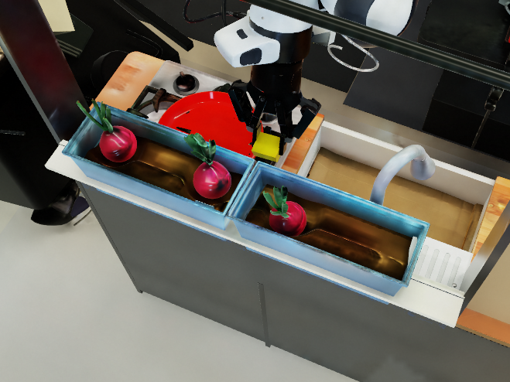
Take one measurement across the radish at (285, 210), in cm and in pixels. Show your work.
Physical span ≈ 4.7 cm
Edge pixels: (270, 214), (302, 207)
Span in pixels = √((302 − 270)² + (214 − 207)²) = 33 px
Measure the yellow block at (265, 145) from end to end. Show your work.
Physical span ≈ 4.1 cm
Edge pixels: (254, 142), (279, 150)
Span in pixels = √((279 − 254)² + (150 − 142)²) = 26 px
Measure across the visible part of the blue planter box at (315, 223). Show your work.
Physical span ≈ 26.6 cm
Edge pixels: (237, 194), (417, 262)
Span in pixels = √((417 − 237)² + (262 − 194)²) = 192 px
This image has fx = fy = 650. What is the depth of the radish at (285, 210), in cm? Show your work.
Distance = focal length × physical span ÷ span in pixels = 650 × 4.7 ÷ 33 = 92.6 cm
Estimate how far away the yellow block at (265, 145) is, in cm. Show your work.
Distance = focal length × physical span ÷ span in pixels = 650 × 4.1 ÷ 26 = 102.5 cm
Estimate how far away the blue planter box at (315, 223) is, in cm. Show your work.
Distance = focal length × physical span ÷ span in pixels = 650 × 26.6 ÷ 192 = 90.1 cm
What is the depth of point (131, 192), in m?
1.00
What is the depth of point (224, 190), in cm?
94.7
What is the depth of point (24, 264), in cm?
166.0
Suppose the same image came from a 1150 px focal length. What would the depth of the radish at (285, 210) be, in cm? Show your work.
Distance = focal length × physical span ÷ span in pixels = 1150 × 4.7 ÷ 33 = 163.8 cm
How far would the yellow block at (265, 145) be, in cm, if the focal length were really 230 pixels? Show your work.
Distance = focal length × physical span ÷ span in pixels = 230 × 4.1 ÷ 26 = 36.3 cm
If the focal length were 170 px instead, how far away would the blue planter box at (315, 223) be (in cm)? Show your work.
Distance = focal length × physical span ÷ span in pixels = 170 × 26.6 ÷ 192 = 23.6 cm
